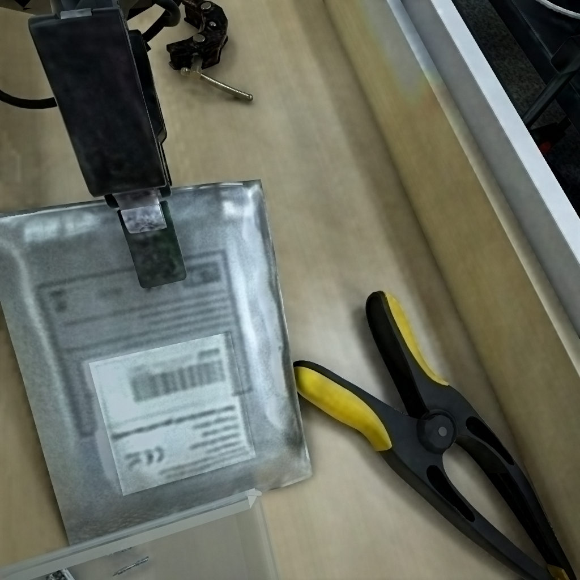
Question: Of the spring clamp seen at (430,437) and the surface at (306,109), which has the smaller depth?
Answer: the spring clamp seen at (430,437)

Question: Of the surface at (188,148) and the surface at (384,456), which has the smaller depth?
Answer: the surface at (384,456)

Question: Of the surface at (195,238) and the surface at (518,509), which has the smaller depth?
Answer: the surface at (195,238)

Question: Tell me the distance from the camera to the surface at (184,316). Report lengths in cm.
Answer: 23.1 centimeters

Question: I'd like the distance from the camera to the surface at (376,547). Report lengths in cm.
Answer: 26.2 centimeters

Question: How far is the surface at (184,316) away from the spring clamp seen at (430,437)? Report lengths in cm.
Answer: 16.5 centimeters

